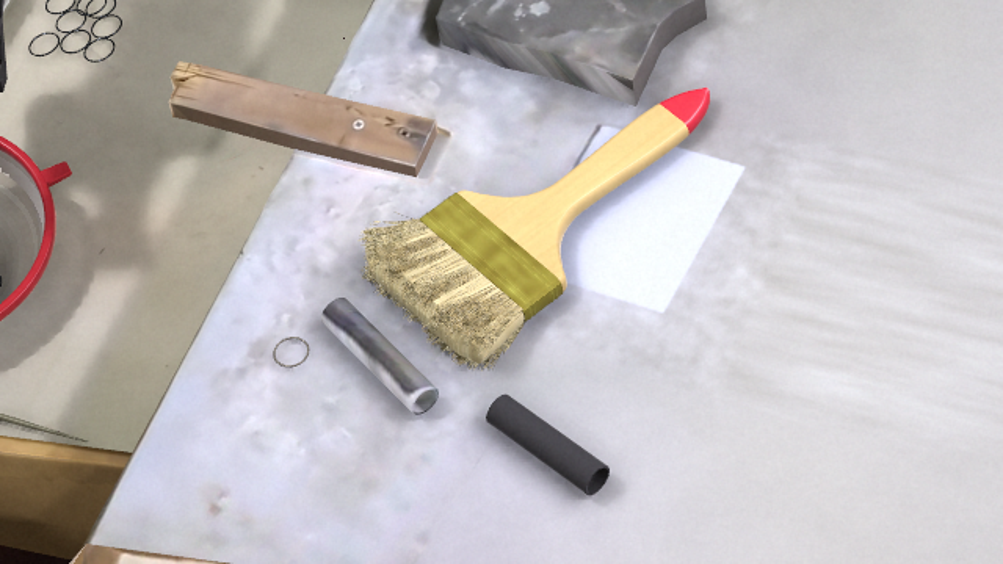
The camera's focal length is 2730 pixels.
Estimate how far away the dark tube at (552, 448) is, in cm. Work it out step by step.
True size ~ 6.2 cm
Edge pixels: (491, 404), (603, 484)
Apparent size = sqrt((603 - 491)**2 + (484 - 404)**2) = 138 px
Depth = focal length * true size / apparent size = 2730 * 6.2 / 138 = 122.7 cm
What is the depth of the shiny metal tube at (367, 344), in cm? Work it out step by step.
True size ~ 7.0 cm
Edge pixels: (327, 304), (430, 407)
Apparent size = sqrt((430 - 327)**2 + (407 - 304)**2) = 146 px
Depth = focal length * true size / apparent size = 2730 * 7.0 / 146 = 130.9 cm
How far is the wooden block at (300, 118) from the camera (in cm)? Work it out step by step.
True size ~ 3.0 cm
Edge pixels: (294, 148), (307, 90)
Apparent size = sqrt((307 - 294)**2 + (148 - 90)**2) = 59 px
Depth = focal length * true size / apparent size = 2730 * 3.0 / 59 = 138.8 cm
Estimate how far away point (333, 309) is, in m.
1.257
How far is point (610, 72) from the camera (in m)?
1.315
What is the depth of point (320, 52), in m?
1.516
